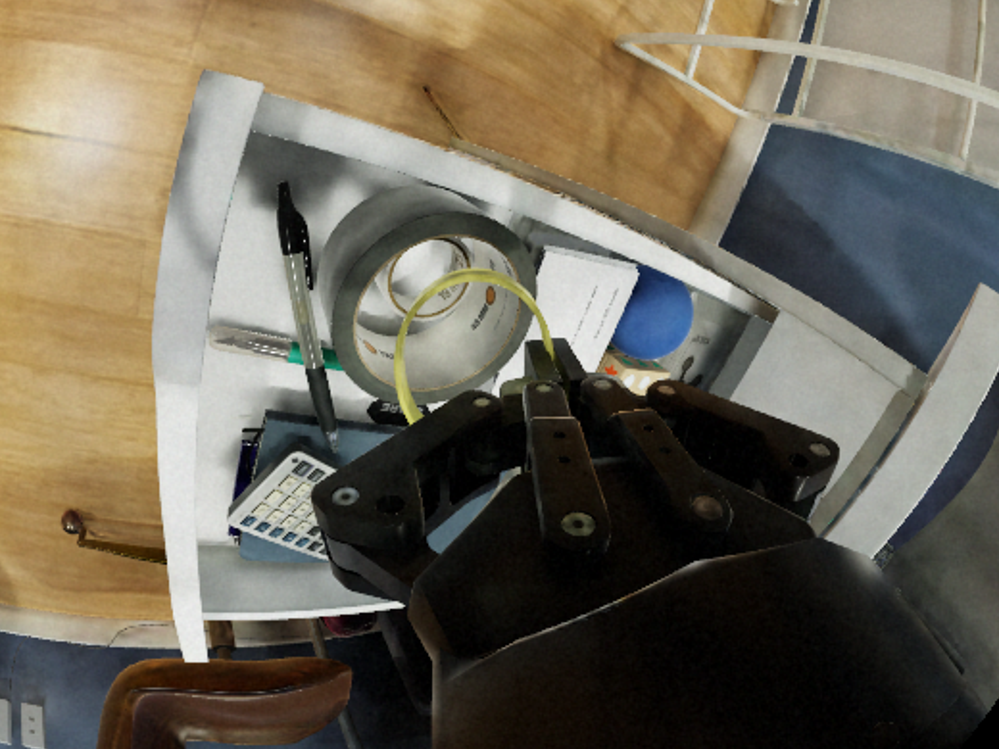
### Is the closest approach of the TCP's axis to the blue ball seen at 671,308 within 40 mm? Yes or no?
no

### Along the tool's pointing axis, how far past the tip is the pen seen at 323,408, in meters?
0.038 m

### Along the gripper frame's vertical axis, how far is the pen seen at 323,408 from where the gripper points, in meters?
down: 0.044 m

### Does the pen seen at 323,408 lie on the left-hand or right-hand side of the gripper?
left

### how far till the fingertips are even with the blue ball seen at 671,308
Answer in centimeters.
8.9 cm

